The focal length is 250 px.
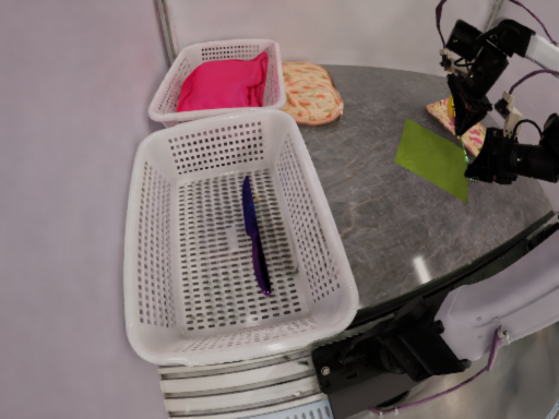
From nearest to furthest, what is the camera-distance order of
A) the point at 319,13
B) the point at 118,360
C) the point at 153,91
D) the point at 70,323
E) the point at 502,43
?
1. the point at 70,323
2. the point at 118,360
3. the point at 502,43
4. the point at 153,91
5. the point at 319,13

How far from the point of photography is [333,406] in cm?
25.4

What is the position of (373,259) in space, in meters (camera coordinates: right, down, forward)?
(0.156, 0.082, 0.383)

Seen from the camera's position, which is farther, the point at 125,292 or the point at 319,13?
the point at 319,13

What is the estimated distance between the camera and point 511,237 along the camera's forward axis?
41.8 centimetres

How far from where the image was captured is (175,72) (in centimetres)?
49.5

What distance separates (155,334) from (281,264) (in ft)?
0.68

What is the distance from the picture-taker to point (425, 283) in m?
0.36

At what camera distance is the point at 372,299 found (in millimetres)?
349

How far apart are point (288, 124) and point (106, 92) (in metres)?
0.28

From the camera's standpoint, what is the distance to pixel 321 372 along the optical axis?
10.71 inches

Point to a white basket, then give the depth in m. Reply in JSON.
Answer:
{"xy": [168, 340], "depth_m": 0.267}

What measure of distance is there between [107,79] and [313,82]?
0.49 m

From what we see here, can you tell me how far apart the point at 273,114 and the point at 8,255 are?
0.39m

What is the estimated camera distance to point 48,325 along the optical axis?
112mm

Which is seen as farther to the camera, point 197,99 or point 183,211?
point 197,99

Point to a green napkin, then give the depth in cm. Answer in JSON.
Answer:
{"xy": [443, 158], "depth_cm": 52.2}

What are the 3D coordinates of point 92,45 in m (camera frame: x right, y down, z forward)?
(-0.225, -0.198, 0.190)

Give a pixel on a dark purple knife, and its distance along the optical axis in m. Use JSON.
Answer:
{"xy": [259, 267], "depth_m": 0.358}

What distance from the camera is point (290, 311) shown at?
33.3 centimetres
